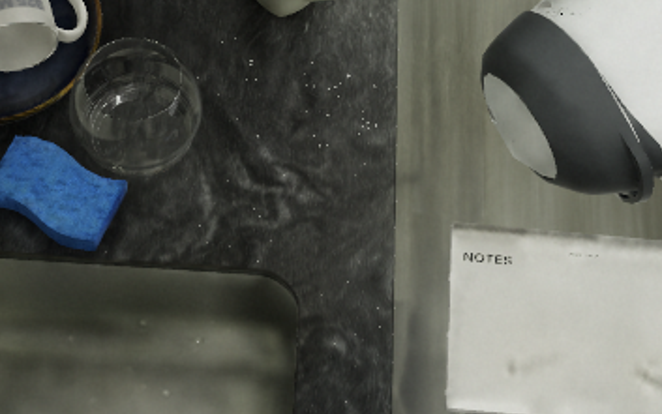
Quick one: the spot at (240, 270) or the spot at (434, 229), which is farther out from the camera?
The spot at (434, 229)
How far back from the lens is the clear glass bowl located at (126, 88), in cm?
About 129 centimeters
I'd like the distance from the camera to the blue sponge located at (75, 190). (in cm)
About 122 centimeters
Does the camera see the spot at (557, 4) from a shorter distance than the spot at (460, 399)? (Y/N)
Y
what is distance of the spot at (572, 253) to the camera
(in cm)
About 138 centimeters
Which one is farther, camera-wise: the spot at (619, 14) or the spot at (291, 394)?
The spot at (291, 394)
